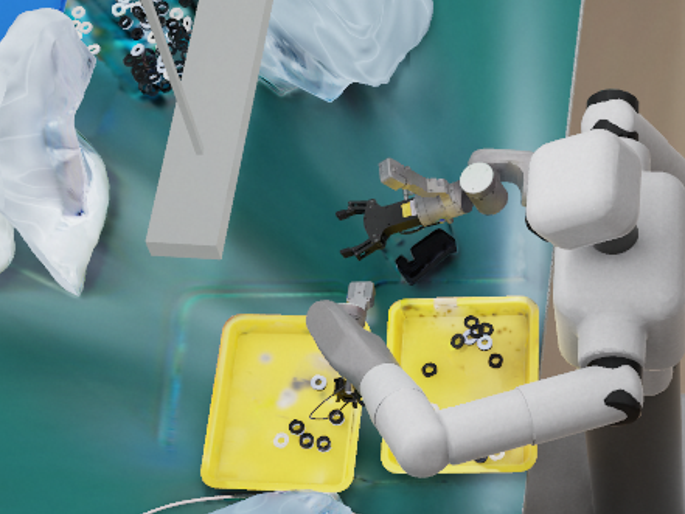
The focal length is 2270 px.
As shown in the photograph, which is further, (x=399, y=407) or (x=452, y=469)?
(x=452, y=469)

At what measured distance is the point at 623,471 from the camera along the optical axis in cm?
393.0

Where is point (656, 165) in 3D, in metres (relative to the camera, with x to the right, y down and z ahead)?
(0.505, -0.147, 3.638)

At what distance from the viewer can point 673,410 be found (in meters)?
3.803

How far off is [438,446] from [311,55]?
110.8 centimetres

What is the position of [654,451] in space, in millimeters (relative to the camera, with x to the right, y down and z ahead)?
(534, 332, 3871)

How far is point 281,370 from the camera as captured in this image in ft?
12.919

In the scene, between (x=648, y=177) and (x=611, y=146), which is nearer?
(x=611, y=146)

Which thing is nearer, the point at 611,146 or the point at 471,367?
the point at 611,146

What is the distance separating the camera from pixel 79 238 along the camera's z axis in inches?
160.43

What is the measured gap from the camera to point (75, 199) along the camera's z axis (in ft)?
13.394

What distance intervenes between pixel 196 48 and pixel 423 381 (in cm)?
138.8

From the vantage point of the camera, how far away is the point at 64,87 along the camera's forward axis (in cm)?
414.1

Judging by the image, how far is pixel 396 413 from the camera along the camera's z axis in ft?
10.883

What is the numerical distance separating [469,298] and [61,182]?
77.3cm

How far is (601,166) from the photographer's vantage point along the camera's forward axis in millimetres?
3215

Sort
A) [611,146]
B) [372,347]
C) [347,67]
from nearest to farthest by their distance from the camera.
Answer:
[611,146]
[372,347]
[347,67]

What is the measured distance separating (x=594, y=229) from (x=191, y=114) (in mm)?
926

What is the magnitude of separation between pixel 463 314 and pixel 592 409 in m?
0.660

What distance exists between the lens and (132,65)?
4.318 m

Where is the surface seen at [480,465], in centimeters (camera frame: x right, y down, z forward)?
(23.2, 34.9, 379.2)

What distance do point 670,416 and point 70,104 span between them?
1227 mm

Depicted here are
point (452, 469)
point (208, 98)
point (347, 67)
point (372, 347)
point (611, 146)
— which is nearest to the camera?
point (208, 98)
